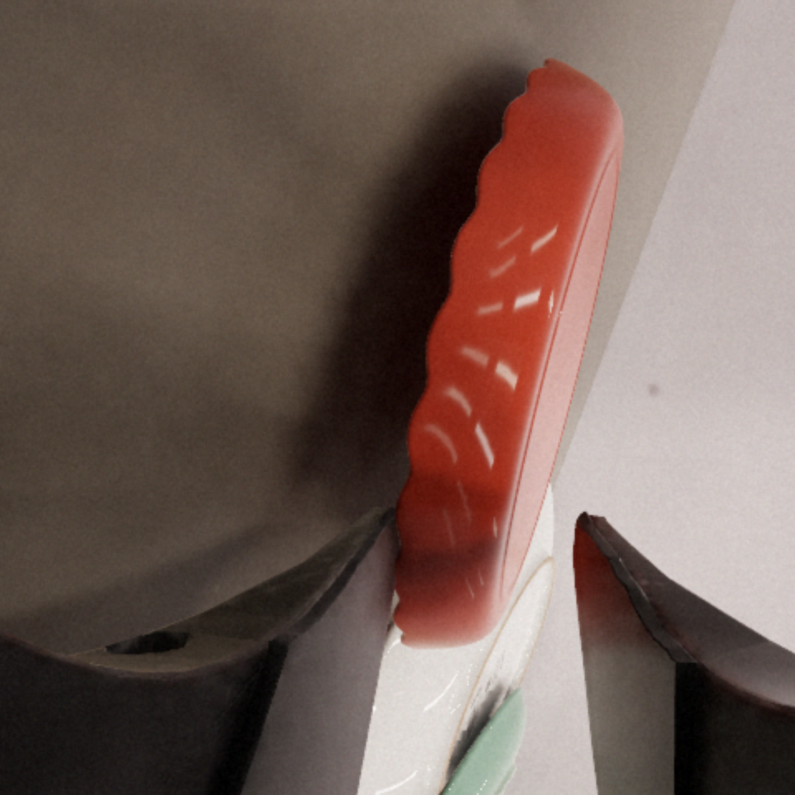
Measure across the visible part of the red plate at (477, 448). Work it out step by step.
True size ~ 14.0 cm
Opposite edges: (429, 649), (574, 69)
Apparent size = sqrt((574 - 429)**2 + (649 - 69)**2) = 598 px
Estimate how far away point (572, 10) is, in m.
0.212
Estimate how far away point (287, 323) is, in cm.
13.6
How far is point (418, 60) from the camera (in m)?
0.146
